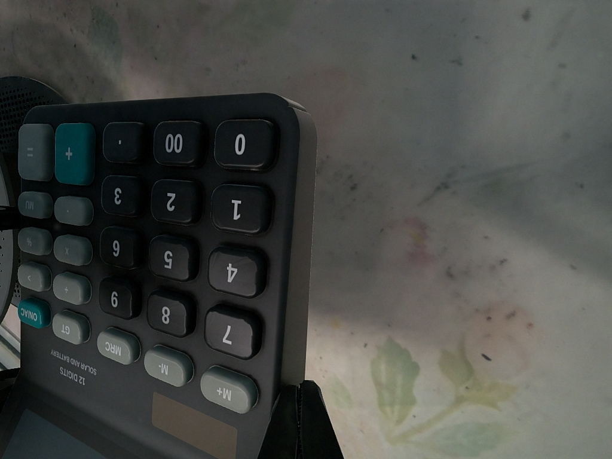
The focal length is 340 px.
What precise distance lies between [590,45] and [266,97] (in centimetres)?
15.3

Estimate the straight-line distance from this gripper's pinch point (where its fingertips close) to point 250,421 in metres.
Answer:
0.014

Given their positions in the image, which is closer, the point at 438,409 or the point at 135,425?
the point at 135,425

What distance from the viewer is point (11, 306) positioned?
0.320m

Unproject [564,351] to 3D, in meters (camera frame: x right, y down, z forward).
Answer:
(0.125, 0.059, 0.166)

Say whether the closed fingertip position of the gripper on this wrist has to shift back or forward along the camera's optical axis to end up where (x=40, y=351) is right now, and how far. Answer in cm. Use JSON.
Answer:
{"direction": "forward", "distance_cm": 3.8}

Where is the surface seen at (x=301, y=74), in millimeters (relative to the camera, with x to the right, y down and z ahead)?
(-3, -87, 192)

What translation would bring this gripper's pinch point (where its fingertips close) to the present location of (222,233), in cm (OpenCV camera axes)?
(-2.1, -4.6, -0.3)

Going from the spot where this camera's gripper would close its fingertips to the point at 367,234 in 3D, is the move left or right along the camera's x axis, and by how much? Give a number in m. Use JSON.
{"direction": "right", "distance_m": 0.036}

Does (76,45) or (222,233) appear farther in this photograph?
(76,45)

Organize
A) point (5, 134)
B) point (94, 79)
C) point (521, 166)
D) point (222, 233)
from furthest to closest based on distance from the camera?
1. point (5, 134)
2. point (94, 79)
3. point (521, 166)
4. point (222, 233)

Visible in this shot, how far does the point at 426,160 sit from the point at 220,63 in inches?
5.32

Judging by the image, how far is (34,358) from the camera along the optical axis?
0.135 m

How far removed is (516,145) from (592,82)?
0.037 m

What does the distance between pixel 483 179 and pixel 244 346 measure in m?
0.142

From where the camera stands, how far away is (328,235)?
7.88 inches

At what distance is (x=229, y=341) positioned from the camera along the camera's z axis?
8.8 cm

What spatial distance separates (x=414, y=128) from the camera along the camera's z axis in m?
0.176

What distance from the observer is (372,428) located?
0.208 metres

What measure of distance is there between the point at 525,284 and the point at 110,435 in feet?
0.608

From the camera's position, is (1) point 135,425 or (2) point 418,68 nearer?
(1) point 135,425

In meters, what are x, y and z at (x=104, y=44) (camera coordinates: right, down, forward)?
(-0.140, -0.128, 0.238)

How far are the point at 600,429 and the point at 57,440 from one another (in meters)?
0.235

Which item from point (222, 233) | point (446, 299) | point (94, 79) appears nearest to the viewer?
point (222, 233)

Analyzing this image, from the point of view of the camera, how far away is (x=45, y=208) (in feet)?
0.400

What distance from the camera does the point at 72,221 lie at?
0.114 metres

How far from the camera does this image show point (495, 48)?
0.520ft
